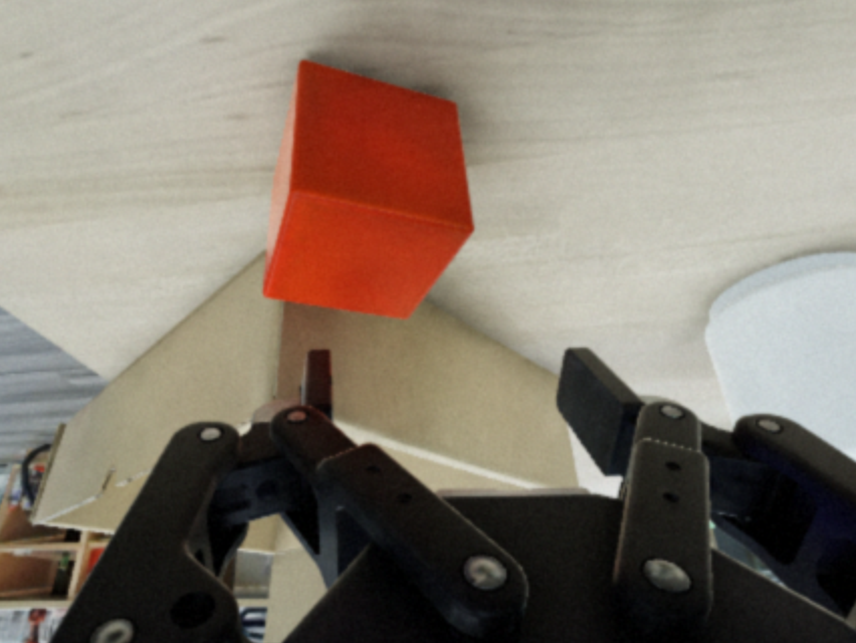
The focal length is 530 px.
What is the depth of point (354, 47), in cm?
15.3
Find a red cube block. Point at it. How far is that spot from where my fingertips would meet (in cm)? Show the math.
Where the fingertips would meet: at (442, 365), depth: about 17.2 cm
Red cube block: at (362, 183), depth: about 13.9 cm
Forward = object depth - fingertip depth = 13.9 - 17.2 = -3.3 cm
Right of the fingertips: about -2.6 cm
Down from the fingertips: about -4.8 cm
Straight-line distance = sqrt(forward^2 + right^2 + down^2) = sqrt((-3.3)^2 + (-2.6)^2 + (-4.8)^2) = 6.4 cm
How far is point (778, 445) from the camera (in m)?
0.109
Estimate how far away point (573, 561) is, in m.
0.084
